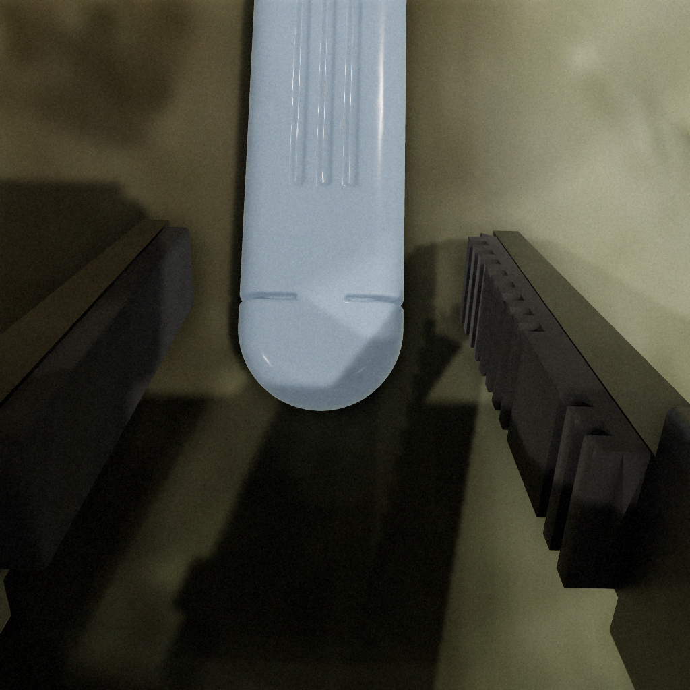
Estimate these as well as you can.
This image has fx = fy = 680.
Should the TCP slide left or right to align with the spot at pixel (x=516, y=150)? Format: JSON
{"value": "right"}
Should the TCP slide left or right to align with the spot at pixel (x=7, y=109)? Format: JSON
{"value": "left"}
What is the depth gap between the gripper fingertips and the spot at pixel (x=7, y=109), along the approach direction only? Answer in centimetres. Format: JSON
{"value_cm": 2.5}
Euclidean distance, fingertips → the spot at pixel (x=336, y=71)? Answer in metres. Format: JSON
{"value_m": 0.030}
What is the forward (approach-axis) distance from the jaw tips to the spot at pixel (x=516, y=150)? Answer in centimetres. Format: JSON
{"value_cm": 2.3}
